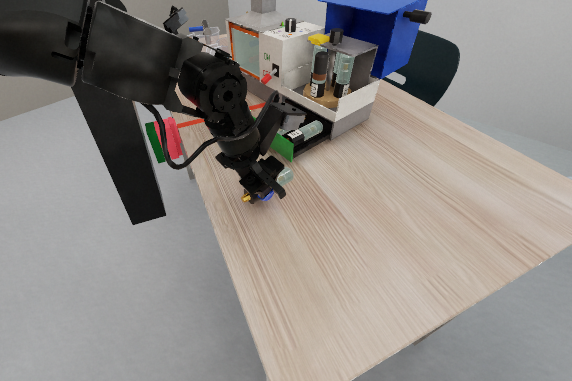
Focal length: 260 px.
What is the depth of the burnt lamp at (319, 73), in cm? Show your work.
True size ≈ 9.3 cm
Opposite edges: (316, 97), (322, 51)
Apparent size = √((322 − 316)² + (97 − 51)²) = 46 px
Depth = focal length × true size / apparent size = 260 × 9.3 / 46 = 52.6 cm
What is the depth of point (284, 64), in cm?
59.0
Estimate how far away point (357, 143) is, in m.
0.562
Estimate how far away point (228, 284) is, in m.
1.083
